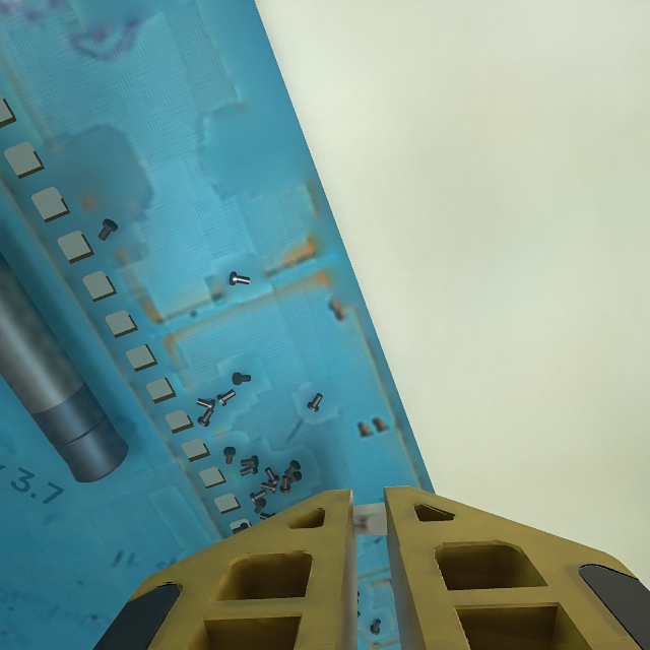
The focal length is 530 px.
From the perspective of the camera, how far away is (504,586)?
0.071 metres

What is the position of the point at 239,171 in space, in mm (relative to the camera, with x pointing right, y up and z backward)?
(-16, 28, -97)

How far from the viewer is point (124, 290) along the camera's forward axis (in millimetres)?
105

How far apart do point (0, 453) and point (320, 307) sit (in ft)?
0.263

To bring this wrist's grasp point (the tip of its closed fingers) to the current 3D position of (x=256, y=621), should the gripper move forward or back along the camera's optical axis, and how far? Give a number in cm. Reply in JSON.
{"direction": "back", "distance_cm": 3.6}

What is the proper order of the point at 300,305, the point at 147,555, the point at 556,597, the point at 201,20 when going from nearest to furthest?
1. the point at 556,597
2. the point at 201,20
3. the point at 300,305
4. the point at 147,555

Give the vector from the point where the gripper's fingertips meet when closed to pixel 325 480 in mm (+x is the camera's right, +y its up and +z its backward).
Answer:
(-8, -4, -34)

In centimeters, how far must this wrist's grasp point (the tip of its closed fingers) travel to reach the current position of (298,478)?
3.3

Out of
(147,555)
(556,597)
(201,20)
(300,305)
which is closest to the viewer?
(556,597)

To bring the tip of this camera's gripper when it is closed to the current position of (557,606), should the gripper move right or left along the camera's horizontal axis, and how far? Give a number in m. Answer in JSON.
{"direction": "right", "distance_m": 0.017}

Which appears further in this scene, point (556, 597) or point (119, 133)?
point (119, 133)

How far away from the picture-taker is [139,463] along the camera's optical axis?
12.2cm

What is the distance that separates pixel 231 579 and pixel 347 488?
0.207ft

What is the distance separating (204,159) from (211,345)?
3.8cm

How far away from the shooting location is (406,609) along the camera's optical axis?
0.067 meters

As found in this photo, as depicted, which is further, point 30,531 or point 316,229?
point 30,531

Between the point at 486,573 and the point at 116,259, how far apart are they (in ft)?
0.275

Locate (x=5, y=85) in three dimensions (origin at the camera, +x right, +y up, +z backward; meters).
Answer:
(-0.054, 0.041, -0.089)

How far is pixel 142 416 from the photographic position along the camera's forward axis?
4.61 inches

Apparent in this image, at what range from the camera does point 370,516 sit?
9.0 centimetres

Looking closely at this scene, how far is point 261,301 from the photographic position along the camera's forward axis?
0.353 feet

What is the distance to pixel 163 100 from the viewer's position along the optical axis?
9.2cm

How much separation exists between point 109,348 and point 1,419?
0.101 ft

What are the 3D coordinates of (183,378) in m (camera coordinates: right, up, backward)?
(-0.031, -0.012, -0.114)

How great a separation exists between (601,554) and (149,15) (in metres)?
0.103

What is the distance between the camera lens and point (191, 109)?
9.2 centimetres

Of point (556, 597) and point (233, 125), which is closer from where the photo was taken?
point (556, 597)
